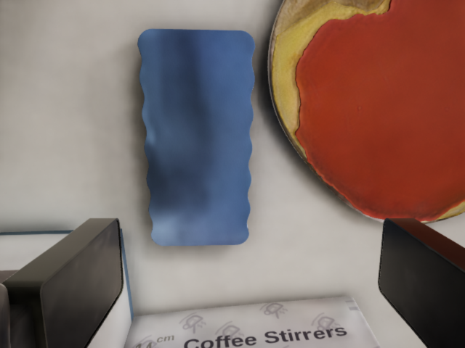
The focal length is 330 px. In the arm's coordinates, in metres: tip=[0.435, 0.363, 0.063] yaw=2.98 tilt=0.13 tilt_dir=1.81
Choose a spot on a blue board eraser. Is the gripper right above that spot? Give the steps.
Blue board eraser: at (207, 68)
Going straight down, the gripper lands at: (235, 172)
Offset right in the picture ≈ -0.013 m
Offset up in the picture ≈ 0.049 m
Picture right, in the arm's axes = (cos(yaw), sin(yaw)) = (cos(2.98), sin(2.98)) = (-0.987, 0.161)
Picture up, in the arm's axes = (-sin(yaw), cos(yaw)) = (-0.161, -0.987)
Move = offset right × picture right + offset up × picture up = -0.013 × (-0.987, 0.161) + 0.049 × (-0.161, -0.987) = (0.005, -0.050) m
Goal = tip + move = (0.435, 0.363) + (0.005, -0.050) = (0.440, 0.313) m
Length of the move = √(0.005² + (-0.050)²) = 0.050 m
Lined up (within 0.02 m)? 0.050 ≥ 0.02, so no
